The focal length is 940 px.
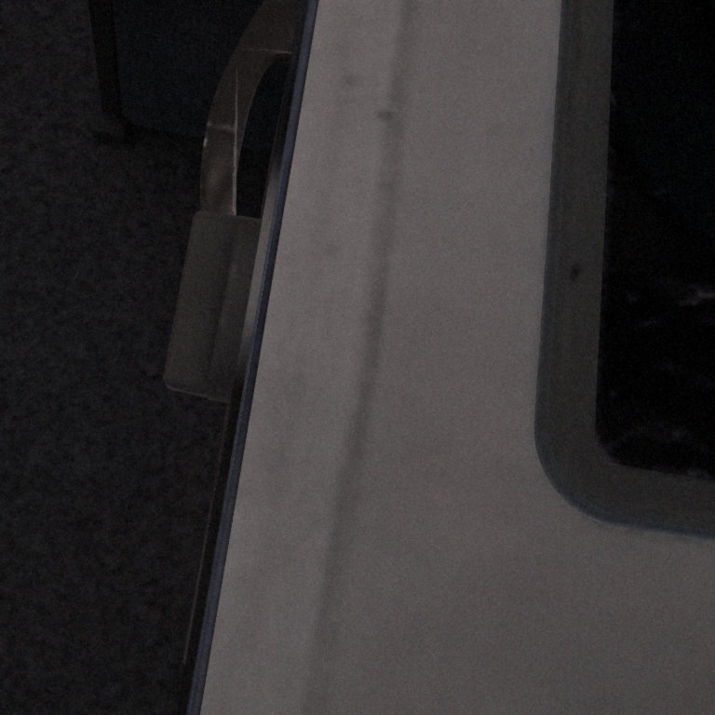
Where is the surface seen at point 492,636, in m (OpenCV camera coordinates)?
(0.019, 0.040, 0.133)

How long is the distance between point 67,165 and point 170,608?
0.39 metres

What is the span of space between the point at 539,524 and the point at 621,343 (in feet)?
0.10

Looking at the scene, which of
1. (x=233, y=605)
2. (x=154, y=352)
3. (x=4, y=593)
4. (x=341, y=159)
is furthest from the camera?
(x=154, y=352)

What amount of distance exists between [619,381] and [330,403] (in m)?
0.04

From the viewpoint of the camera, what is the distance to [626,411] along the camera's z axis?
14.3cm

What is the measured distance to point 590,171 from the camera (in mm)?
154

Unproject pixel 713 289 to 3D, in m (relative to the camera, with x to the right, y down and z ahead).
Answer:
(0.058, -0.011, 0.152)

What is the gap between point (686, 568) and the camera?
14.2cm

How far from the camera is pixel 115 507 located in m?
0.75

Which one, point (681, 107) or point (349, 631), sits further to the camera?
point (681, 107)

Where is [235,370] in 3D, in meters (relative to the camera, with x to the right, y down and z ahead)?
(-0.025, 0.003, 0.190)

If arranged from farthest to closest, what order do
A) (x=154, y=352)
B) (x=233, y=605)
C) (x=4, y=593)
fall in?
(x=154, y=352) → (x=4, y=593) → (x=233, y=605)

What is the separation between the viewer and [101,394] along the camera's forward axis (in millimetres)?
771

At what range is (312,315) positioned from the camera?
14.2 centimetres

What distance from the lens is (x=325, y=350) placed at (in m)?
0.14

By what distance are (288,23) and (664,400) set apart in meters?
0.23

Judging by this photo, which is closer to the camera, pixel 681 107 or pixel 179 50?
pixel 681 107

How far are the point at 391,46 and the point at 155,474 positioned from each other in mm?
643

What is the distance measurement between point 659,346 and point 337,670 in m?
0.07

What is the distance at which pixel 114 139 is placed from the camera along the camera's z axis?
2.721ft

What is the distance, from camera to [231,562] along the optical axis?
0.425 ft

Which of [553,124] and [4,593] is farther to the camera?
[4,593]
